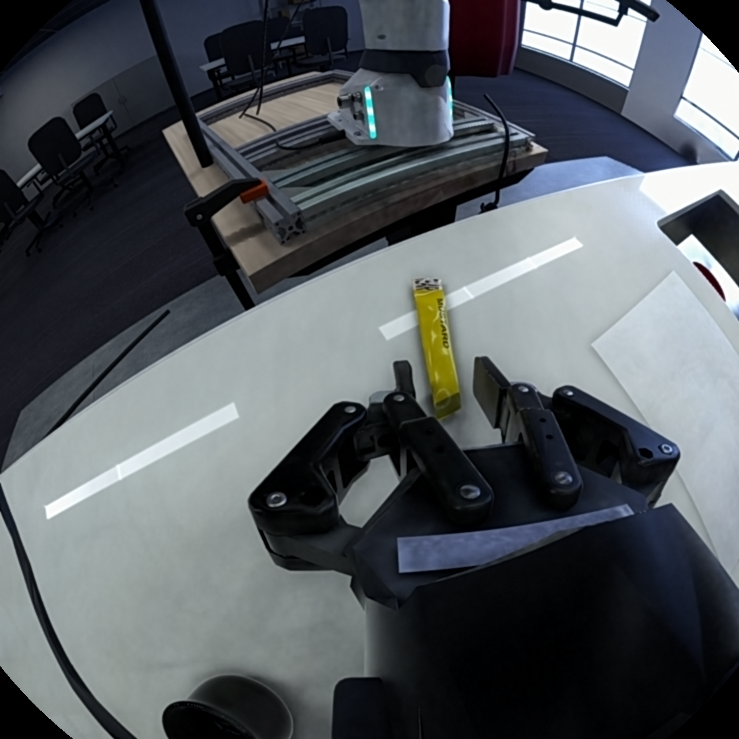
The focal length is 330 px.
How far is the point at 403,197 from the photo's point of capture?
401 millimetres

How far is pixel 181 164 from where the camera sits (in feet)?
1.79

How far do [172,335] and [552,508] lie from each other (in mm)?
1573

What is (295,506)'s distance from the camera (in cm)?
7.4

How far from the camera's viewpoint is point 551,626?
2.5cm

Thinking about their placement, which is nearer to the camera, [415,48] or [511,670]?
[511,670]

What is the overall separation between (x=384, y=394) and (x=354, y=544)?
77 mm

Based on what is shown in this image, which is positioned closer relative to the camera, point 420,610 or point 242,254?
point 420,610

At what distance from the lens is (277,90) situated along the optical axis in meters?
0.69

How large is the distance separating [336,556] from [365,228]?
0.41 m

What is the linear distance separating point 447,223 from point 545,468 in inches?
20.83

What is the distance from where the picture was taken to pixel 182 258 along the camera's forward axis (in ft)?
5.10

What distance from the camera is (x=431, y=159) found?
0.39 m

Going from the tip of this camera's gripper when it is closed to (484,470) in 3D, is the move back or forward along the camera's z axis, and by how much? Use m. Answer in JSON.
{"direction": "back", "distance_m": 0.084}

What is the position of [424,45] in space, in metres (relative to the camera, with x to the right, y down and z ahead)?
(0.065, -0.386, 0.248)

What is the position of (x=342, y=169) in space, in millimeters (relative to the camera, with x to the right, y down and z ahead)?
(-38, -286, 406)

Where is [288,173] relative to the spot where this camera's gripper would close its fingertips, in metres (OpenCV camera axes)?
(-0.150, -0.277, 0.222)

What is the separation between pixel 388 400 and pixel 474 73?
160.1cm

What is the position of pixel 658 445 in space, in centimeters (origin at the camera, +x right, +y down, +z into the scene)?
(9.5, 2.5, 7.5)

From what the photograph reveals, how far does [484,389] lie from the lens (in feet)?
0.48

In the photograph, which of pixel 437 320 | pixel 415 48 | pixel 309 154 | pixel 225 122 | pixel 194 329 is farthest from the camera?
pixel 194 329

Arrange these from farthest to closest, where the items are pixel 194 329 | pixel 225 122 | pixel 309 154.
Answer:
1. pixel 194 329
2. pixel 225 122
3. pixel 309 154

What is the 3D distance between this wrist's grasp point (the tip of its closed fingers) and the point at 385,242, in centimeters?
142.3

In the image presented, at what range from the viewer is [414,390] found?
13.1 centimetres

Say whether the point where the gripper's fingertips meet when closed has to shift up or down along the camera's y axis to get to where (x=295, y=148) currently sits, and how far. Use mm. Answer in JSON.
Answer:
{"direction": "up", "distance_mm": 334}

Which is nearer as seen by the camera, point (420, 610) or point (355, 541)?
point (420, 610)

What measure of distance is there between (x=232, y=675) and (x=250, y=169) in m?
0.56
